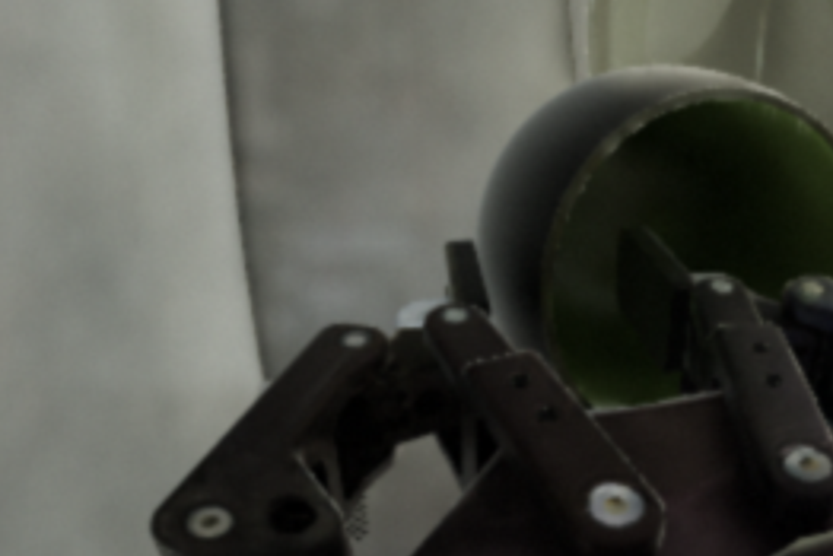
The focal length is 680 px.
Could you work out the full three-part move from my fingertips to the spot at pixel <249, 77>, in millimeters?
127 mm to the left; 13 mm up; 254 mm forward
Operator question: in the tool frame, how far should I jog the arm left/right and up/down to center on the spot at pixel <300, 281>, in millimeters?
99 mm to the left; 114 mm down
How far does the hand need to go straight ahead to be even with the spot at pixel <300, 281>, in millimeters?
233 mm
